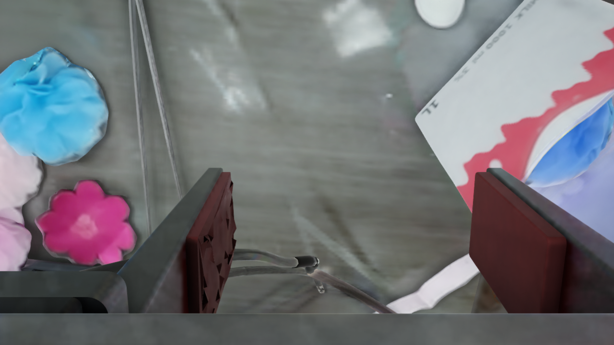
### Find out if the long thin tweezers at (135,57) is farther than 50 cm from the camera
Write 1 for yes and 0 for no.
0

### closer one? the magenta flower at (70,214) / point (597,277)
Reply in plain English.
point (597,277)

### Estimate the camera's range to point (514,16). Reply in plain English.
23.4 cm.

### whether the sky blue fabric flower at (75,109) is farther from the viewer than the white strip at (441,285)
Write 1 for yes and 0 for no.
0

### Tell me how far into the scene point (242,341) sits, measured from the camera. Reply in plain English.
Looks like 4.4 cm.

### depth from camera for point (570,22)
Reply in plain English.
Its depth is about 20.0 cm.

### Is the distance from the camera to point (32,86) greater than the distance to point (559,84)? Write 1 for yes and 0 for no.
1

